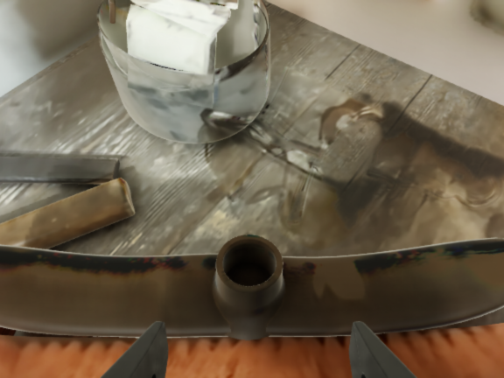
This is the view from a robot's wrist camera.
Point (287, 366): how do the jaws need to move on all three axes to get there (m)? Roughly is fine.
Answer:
0.02 m to the right, 0.09 m down, 0.06 m forward
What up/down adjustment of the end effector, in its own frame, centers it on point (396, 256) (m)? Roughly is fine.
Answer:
0.04 m down
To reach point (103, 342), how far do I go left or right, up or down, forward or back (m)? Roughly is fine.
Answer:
0.08 m to the left, 0.07 m down, 0.05 m forward
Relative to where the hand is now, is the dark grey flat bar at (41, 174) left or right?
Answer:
left
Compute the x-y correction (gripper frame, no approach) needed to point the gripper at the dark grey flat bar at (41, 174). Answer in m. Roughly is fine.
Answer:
0.20 m to the left, 0.06 m down
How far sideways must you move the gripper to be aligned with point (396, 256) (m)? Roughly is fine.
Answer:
0.08 m to the right
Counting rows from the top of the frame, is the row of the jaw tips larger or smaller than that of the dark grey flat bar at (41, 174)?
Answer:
larger
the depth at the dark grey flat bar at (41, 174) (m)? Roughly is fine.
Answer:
approx. 0.37 m
